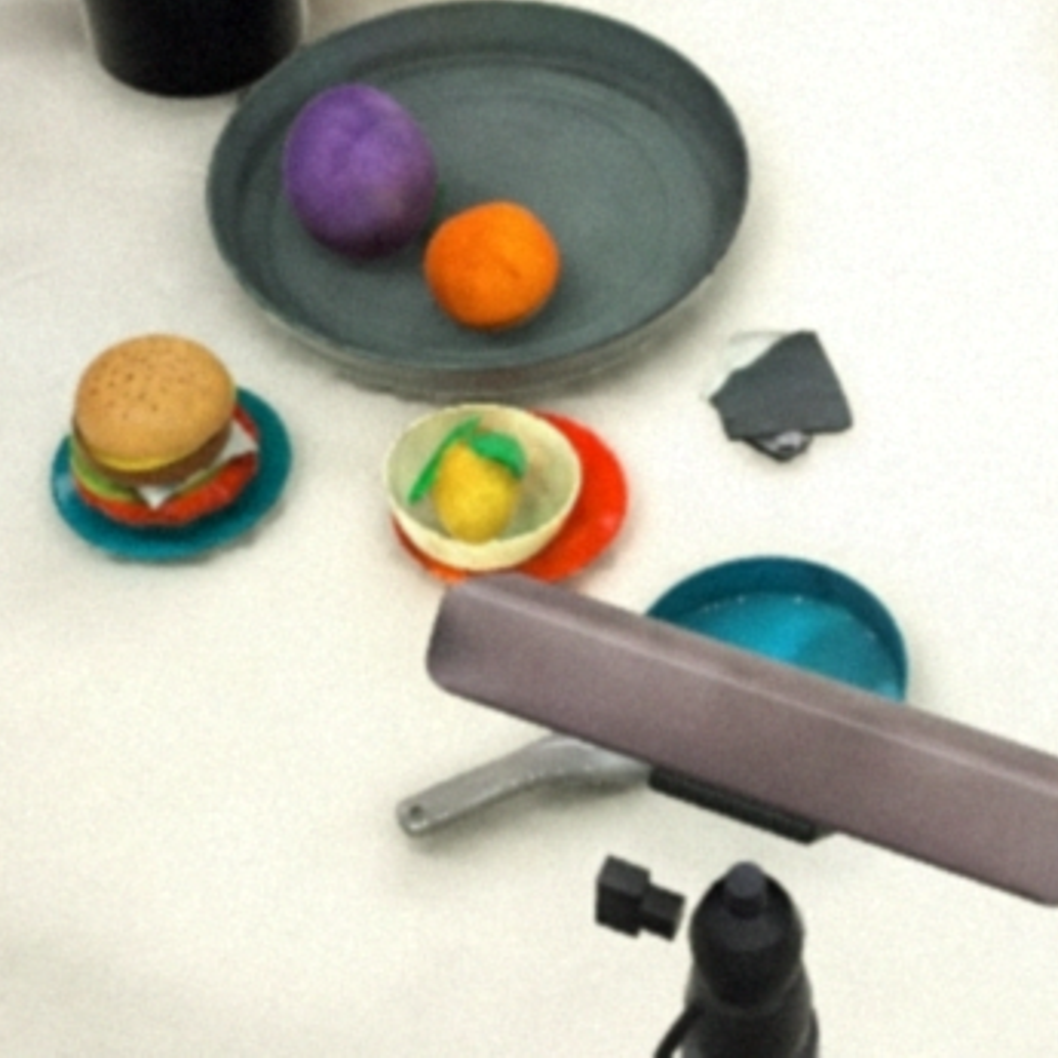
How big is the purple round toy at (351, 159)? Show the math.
Physical span ≈ 8.2 cm
Edge pixels: (319, 95), (397, 251)
Span in the image = √((397 - 319)² + (251 - 95)²) = 174 px
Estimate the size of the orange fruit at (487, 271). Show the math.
Physical span ≈ 5.8 cm
Edge pixels: (436, 297), (551, 239)
Span in the image = √((551 - 436)² + (297 - 239)²) = 129 px
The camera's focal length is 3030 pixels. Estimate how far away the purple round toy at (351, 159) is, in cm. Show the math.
Depth = focal length × physical span / span in the image = 3030 × 8.2 / 174 = 142.8 cm
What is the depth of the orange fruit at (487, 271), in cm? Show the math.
Depth = focal length × physical span / span in the image = 3030 × 5.8 / 129 = 136.2 cm
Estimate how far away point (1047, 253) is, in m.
1.420
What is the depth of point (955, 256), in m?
1.417
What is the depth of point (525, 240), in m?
1.349
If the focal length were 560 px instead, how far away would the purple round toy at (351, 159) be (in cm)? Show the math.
Depth = focal length × physical span / span in the image = 560 × 8.2 / 174 = 26.4 cm
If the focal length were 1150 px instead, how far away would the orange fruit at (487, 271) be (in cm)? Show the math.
Depth = focal length × physical span / span in the image = 1150 × 5.8 / 129 = 51.7 cm
